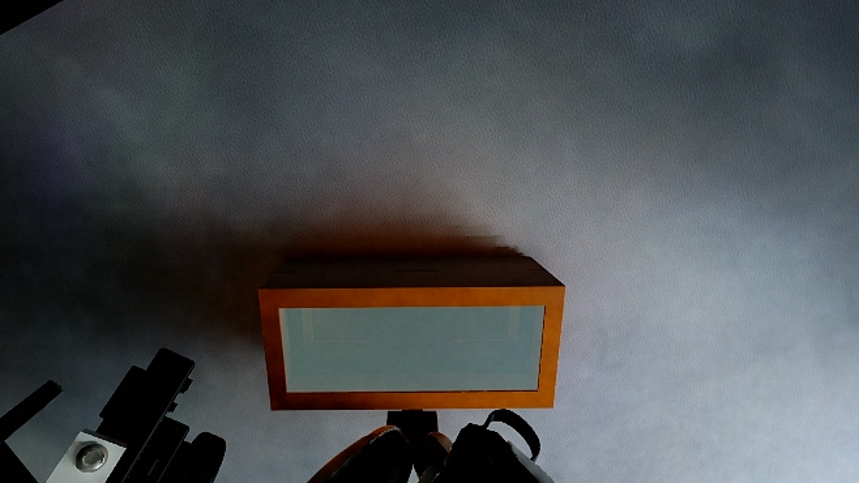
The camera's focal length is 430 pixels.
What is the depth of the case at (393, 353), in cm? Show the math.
Physical size ≈ 13.1 cm
Endpoints: (265, 355), (558, 352)
Size in the image = √((558 − 265)² + (355 − 352)²) = 293 px
Distance = focal length × physical size / size in the image = 430 × 13.1 / 293 = 19.2 cm
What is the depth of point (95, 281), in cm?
23.9
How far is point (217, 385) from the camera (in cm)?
25.8
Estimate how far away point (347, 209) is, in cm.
22.8
